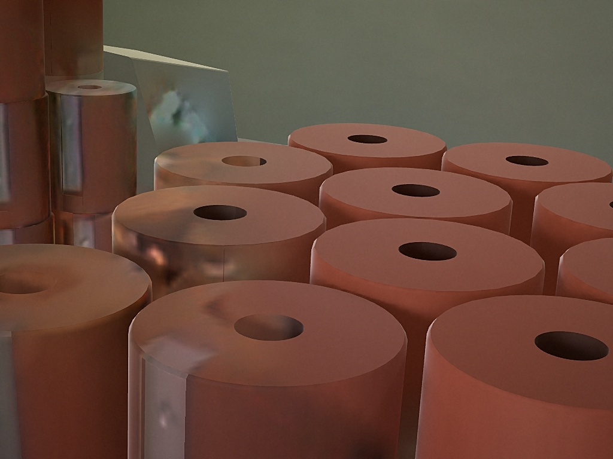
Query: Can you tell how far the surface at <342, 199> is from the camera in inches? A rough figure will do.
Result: 16 inches
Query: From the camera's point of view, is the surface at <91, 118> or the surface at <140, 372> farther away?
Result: The surface at <91, 118>
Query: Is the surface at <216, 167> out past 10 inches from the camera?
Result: Yep
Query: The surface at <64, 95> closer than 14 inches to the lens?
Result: Nope
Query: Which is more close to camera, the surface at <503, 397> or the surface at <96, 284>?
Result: The surface at <503, 397>
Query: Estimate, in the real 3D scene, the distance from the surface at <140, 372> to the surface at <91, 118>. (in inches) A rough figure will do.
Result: 24 inches
